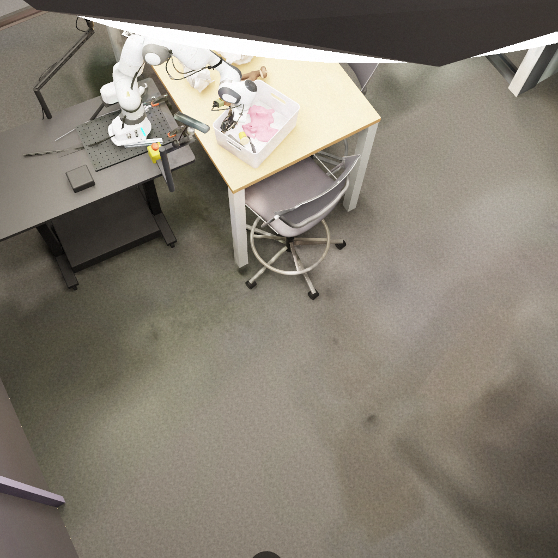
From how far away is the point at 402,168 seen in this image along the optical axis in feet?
14.987

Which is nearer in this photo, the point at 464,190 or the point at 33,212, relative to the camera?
the point at 33,212

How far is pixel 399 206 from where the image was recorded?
174.95 inches

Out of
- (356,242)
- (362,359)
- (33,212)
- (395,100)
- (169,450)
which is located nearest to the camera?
(33,212)

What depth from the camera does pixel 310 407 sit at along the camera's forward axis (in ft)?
12.702

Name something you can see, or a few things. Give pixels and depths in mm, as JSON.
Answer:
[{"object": "chair", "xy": [301, 206], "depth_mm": 3228}]

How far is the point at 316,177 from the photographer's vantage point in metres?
3.599

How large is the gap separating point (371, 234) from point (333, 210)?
1.001 feet

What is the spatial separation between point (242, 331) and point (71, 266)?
1.122 m

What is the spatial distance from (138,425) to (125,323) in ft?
2.118

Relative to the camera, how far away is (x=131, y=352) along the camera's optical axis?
3972mm

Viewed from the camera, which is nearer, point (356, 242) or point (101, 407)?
point (101, 407)

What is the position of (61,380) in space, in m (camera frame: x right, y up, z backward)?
(-1.306, -0.610, -3.890)

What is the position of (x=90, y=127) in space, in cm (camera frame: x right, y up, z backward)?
(-101.0, 81.1, -346.7)

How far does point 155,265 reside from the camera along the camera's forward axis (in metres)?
4.211

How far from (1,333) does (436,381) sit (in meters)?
2.686

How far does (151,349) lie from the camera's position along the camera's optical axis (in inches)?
156.87

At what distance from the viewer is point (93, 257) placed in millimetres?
4021
